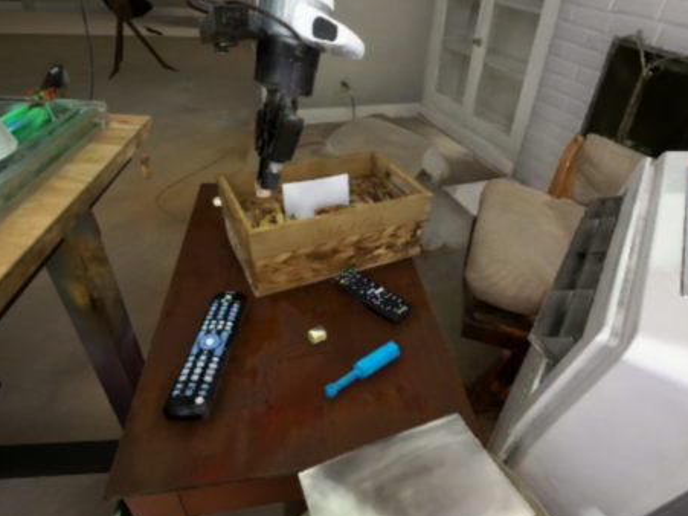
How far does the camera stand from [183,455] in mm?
471

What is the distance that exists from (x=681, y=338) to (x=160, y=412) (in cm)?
50.9

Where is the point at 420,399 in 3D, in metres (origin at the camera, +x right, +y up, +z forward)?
(0.095, -0.173, 0.525)

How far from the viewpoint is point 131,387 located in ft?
2.571

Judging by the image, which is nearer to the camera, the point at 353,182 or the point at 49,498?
the point at 353,182

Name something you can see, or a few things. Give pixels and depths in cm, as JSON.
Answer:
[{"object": "small black remote", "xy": [354, 281], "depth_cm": 67.5}, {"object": "wooden box", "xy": [276, 248], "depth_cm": 62.9}, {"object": "white card", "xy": [325, 196], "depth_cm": 82.8}, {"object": "black tv remote", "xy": [220, 316], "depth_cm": 59.6}]

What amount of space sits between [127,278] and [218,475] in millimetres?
1303

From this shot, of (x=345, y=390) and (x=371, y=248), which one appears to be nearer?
(x=345, y=390)

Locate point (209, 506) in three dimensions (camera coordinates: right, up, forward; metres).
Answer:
(-0.151, -0.283, 0.513)

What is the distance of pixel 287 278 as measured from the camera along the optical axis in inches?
26.22

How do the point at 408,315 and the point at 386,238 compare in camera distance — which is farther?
the point at 386,238

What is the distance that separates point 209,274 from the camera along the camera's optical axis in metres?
0.718

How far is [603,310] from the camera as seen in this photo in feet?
1.091

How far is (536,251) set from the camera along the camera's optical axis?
0.969m

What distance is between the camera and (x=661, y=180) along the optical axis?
0.502m

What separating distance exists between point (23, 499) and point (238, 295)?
0.786m

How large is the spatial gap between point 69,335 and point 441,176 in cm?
127.3

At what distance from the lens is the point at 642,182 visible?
521mm
